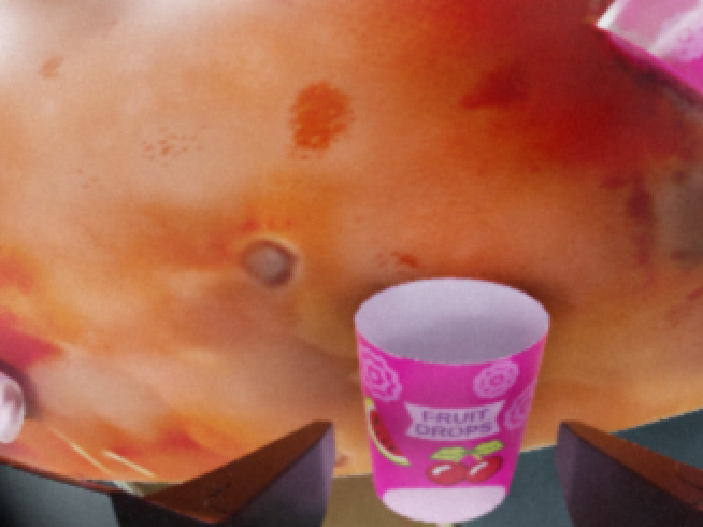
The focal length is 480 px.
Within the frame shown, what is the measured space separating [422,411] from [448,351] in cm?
3.0

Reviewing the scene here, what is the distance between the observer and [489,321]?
114 mm

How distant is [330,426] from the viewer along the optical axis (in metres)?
0.10

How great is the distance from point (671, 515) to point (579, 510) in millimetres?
32

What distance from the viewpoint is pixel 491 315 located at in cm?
11.2

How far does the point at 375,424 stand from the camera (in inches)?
4.31

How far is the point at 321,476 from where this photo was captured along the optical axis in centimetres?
9.0

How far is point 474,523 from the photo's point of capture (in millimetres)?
214

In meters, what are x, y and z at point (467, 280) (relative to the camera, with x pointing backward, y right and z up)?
(-0.110, 0.027, -0.004)

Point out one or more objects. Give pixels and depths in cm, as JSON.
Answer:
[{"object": "pink cylinder", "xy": [418, 386], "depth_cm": 9.2}]

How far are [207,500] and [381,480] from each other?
0.240ft

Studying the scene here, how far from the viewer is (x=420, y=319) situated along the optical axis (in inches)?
4.60

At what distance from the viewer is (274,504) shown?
0.223ft

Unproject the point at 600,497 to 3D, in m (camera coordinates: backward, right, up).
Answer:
(-0.072, 0.044, -0.043)

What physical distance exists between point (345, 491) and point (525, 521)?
1.367 feet
